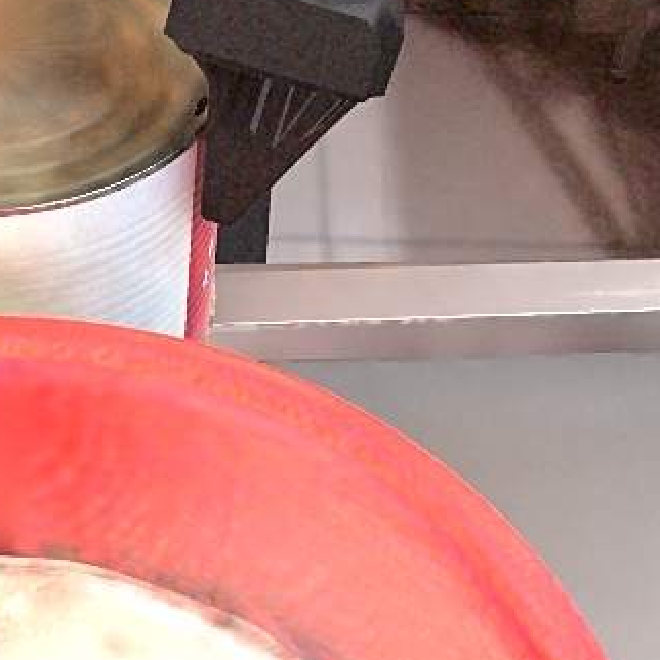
Query: How far from the camera would you say the red plastic bowl located at 46,413 is, in centimeters? Answer in JSON.
Result: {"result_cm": 51.0}
Query: Estimate the true distance between the metal rail located at 474,308 and the red plastic bowl located at 46,413. Answer in centimeters. Answer in JSON.
Result: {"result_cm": 21.6}
Query: What's the camera depth reading for point 447,392, in centimeters? Answer in JSON.
Result: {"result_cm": 67.9}
Query: How far away from the viewer does point 484,466 sit, in centimeters? Answer in JSON.
Result: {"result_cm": 65.6}
Query: distance from camera to the metal rail located at 474,308, in centimeters? Answer in JSON.
Result: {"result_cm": 68.0}
Query: Let me check the distance from point 363,480 to point 484,466. Answer in centimeters. Answer in JSON.
Result: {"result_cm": 18.1}
Query: I'd like the distance from the camera to point 31,400. Answer in centimeters. Answer in JSON.
Result: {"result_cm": 50.7}
Query: More than 30 cm between the camera and point 320,60? Answer in JSON.
Result: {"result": true}
